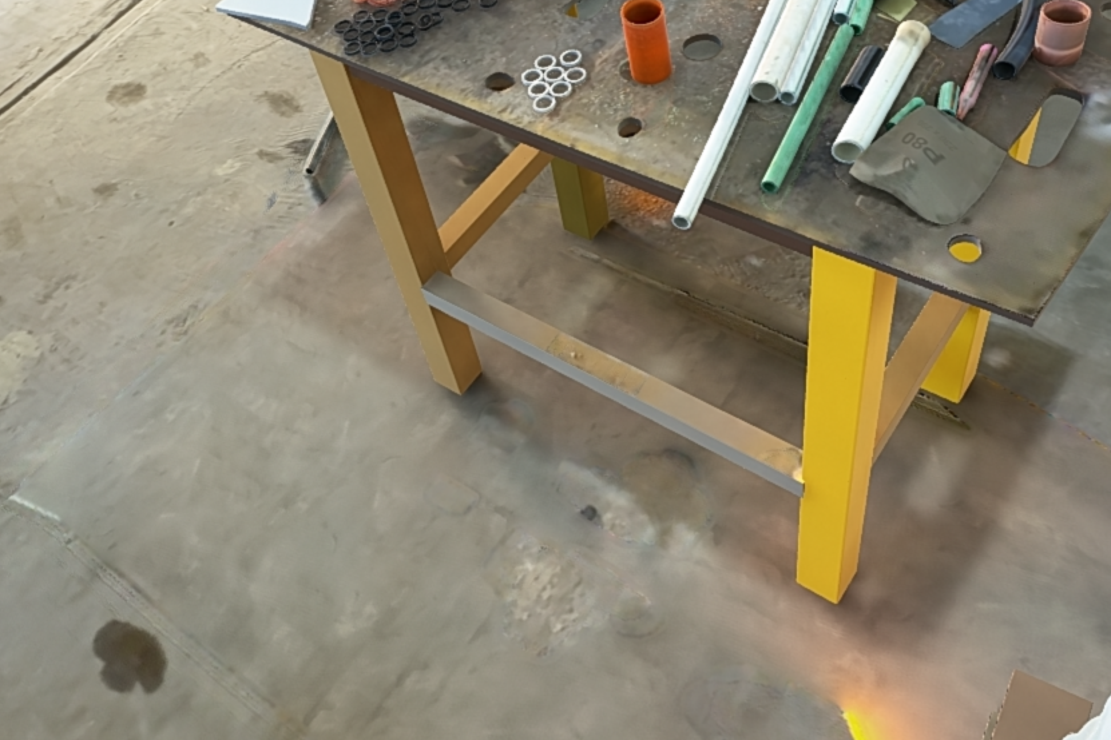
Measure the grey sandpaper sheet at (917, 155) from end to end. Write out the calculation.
Real span ≈ 11.8 cm
Edges: (883, 134), (982, 194)
Span in the image = sqrt((982 - 883)^2 + (194 - 134)^2) = 116 px
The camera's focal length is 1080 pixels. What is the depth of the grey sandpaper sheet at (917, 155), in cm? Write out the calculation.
Depth = focal length * real span / span in the image = 1080 * 11.8 / 116 = 109.9 cm
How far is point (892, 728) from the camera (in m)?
1.531
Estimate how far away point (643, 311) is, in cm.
207.3
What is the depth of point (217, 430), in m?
2.098
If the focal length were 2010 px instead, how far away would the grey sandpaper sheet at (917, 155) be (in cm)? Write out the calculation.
Depth = focal length * real span / span in the image = 2010 * 11.8 / 116 = 204.5 cm
